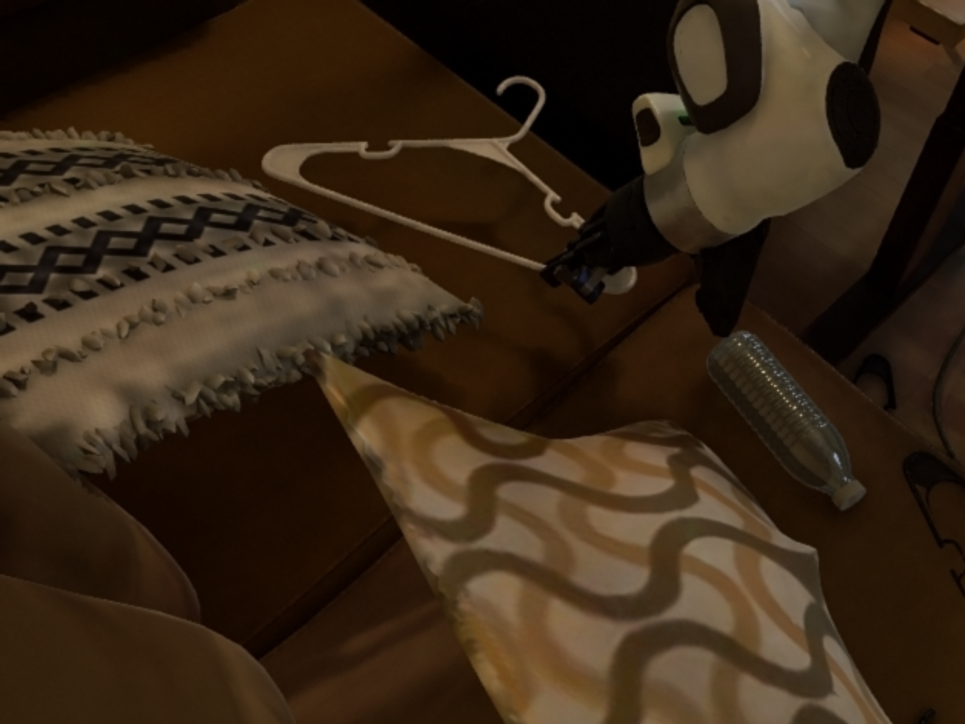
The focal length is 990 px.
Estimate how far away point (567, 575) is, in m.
0.619
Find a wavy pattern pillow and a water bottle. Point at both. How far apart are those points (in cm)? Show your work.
Wavy pattern pillow: at (607, 581), depth ≈ 62.9 cm
Water bottle: at (781, 422), depth ≈ 92.4 cm
Offset in the image plane ≈ 19.8 cm
Depth offset = 92.4 - 62.9 = 29.5 cm
Total distance = sqrt(offset in the image plane^2 + depth offset^2) = sqrt(19.8^2 + 29.5^2) = 35.5 cm
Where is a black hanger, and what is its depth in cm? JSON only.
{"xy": [927, 462], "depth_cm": 96.8}
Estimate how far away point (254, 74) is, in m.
1.188
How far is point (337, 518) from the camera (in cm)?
89.1
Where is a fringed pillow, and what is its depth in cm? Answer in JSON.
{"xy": [140, 244], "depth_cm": 74.8}
